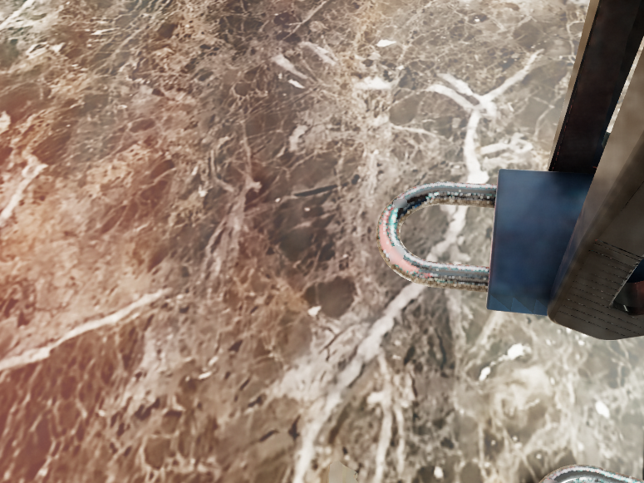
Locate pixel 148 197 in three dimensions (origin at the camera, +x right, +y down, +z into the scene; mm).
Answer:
(-67, -17, 242)

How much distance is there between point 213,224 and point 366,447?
0.101 m

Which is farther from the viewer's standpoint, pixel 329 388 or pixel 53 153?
pixel 53 153

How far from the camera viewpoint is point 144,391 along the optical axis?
0.189 metres

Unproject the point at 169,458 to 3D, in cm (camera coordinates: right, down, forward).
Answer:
(-4.3, 6.2, 17.6)

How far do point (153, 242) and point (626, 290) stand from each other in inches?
6.35

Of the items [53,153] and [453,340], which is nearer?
[453,340]

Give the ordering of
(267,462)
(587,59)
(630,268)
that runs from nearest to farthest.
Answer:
(630,268) < (587,59) < (267,462)

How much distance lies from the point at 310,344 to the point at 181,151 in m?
0.107

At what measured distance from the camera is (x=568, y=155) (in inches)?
5.78

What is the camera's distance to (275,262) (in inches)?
8.59

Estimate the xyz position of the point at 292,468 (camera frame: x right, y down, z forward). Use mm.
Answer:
(-8, 63, 172)

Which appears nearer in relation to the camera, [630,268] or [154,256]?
[630,268]

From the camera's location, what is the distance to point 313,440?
176 millimetres

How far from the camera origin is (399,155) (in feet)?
0.816

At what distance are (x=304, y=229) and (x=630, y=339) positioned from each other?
0.114 m

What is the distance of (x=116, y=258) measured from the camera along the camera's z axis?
22.4cm

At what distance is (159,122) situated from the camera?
0.886 feet

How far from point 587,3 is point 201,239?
223 millimetres

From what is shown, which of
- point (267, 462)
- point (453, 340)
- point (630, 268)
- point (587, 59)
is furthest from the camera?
point (453, 340)

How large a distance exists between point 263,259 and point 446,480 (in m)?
0.096

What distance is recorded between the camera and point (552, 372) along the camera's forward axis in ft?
0.607

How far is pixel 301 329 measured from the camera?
200 millimetres
